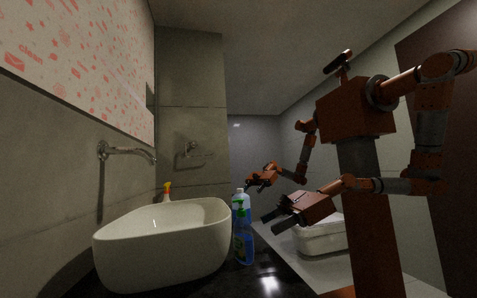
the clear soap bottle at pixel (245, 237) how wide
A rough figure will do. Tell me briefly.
Roughly 2 in.
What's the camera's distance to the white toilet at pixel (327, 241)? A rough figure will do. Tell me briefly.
Its depth is about 72 in.
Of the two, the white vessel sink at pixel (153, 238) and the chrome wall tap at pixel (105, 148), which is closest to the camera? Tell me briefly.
The white vessel sink, by the look of it.
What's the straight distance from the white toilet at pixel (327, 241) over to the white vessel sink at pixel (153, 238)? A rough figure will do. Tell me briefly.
I get 81 in.
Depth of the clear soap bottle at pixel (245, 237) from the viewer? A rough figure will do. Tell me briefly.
The camera is 17 in from the clear soap bottle at pixel (245, 237).
